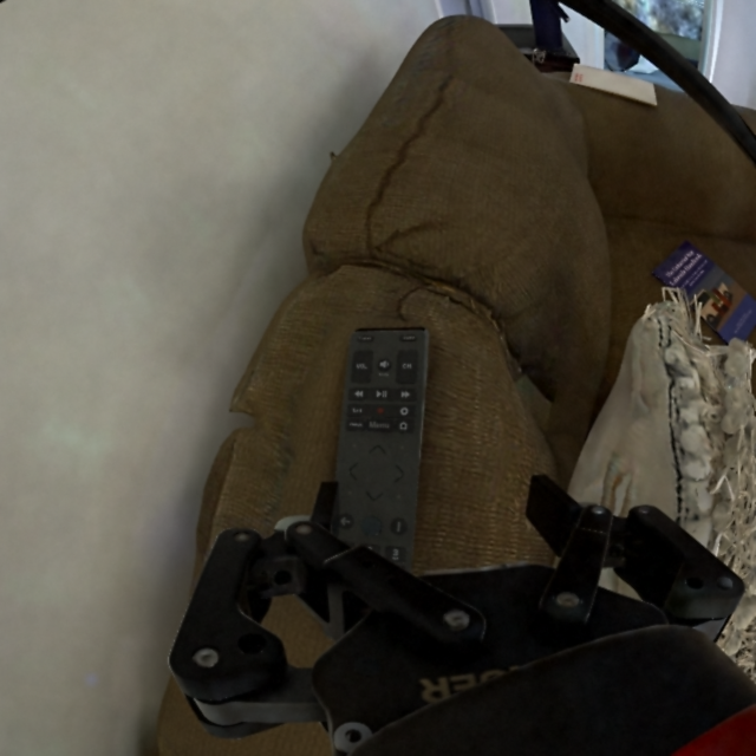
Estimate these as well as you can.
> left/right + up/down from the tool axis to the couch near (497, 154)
right: 9.6 cm, up: 24.5 cm
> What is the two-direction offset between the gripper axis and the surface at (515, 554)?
right: 6.7 cm, down: 7.3 cm
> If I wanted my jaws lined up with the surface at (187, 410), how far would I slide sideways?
left: 21.1 cm
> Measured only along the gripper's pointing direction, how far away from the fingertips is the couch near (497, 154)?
approximately 16.9 cm
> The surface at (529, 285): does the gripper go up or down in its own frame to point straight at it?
up
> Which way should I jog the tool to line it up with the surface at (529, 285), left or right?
right
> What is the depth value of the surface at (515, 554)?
approximately 21.5 cm
